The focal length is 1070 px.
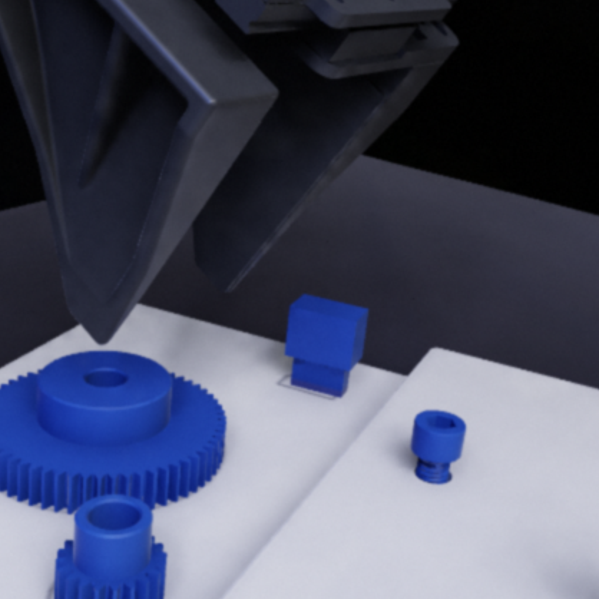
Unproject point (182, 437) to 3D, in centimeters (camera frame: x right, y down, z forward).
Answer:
(-2.9, 3.5, 27.0)

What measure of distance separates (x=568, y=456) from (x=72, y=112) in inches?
5.87

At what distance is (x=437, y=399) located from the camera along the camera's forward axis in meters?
0.295

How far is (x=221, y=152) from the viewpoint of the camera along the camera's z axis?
19.8 cm

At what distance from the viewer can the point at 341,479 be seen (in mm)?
251

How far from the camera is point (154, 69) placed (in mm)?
205

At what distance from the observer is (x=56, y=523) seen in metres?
0.248

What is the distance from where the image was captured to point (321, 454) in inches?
11.35

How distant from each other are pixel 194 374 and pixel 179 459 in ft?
0.223

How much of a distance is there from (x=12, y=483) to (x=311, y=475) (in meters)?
0.074

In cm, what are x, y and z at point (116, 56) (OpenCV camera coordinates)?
(-3.3, -4.4, 19.3)

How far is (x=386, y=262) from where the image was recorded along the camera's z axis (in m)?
0.459

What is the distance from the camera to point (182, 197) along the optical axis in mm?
202

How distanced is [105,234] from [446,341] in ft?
0.612

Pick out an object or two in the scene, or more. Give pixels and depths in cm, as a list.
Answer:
- small blue bolt (433, 467): 25.2 cm
- small blue gear (128, 562): 21.4 cm
